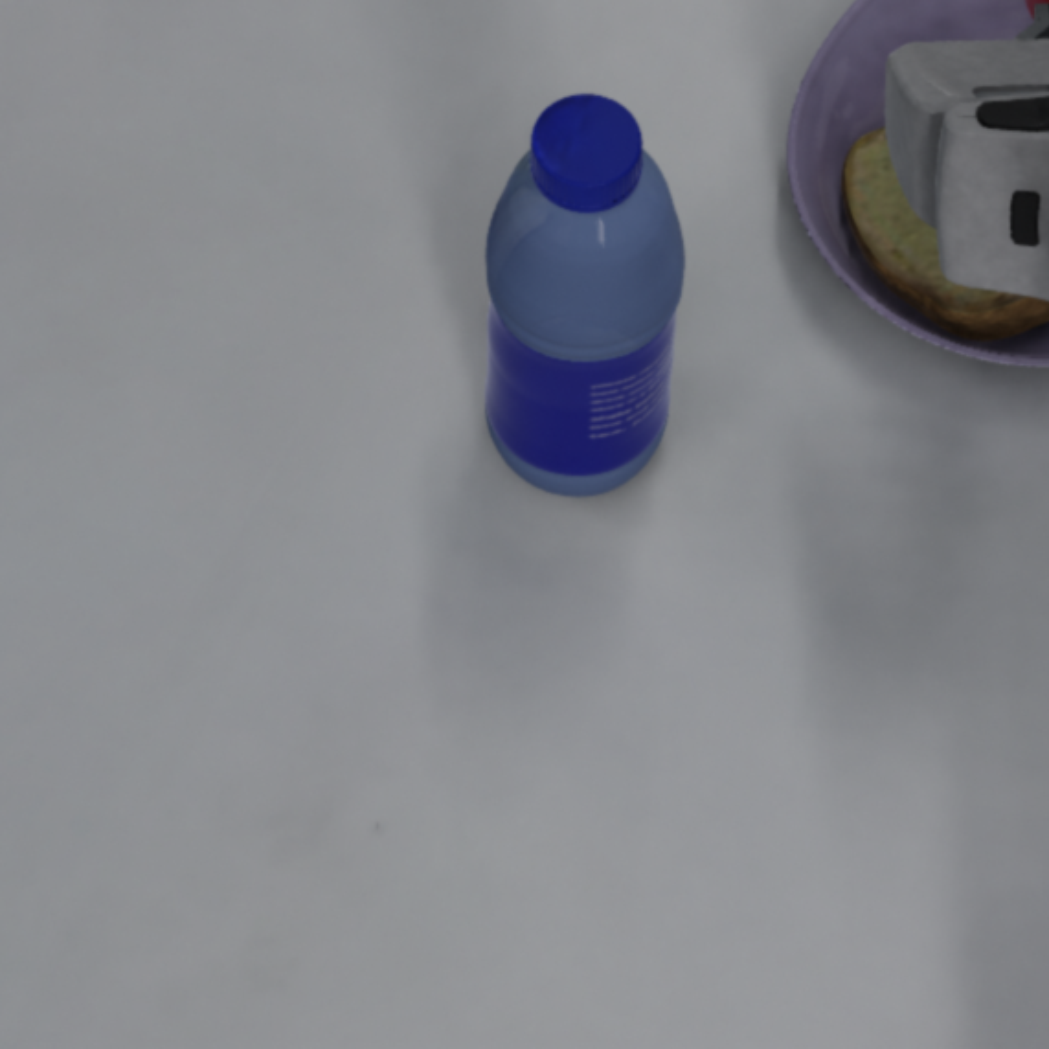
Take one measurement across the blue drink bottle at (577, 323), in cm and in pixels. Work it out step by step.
Physical span ≈ 7.1 cm
Edge pixels: (487, 323), (675, 323)
Span in pixels = 675 - 487 = 188 px
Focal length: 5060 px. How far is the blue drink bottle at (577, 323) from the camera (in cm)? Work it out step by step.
Depth = focal length * physical span / span in pixels = 5060 * 7.1 / 188 = 191.1 cm
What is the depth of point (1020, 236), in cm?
175.5
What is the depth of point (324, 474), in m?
1.978
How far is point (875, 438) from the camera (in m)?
1.985
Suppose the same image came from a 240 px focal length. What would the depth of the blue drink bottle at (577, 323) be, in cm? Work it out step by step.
Depth = focal length * physical span / span in pixels = 240 * 7.1 / 188 = 9.1 cm
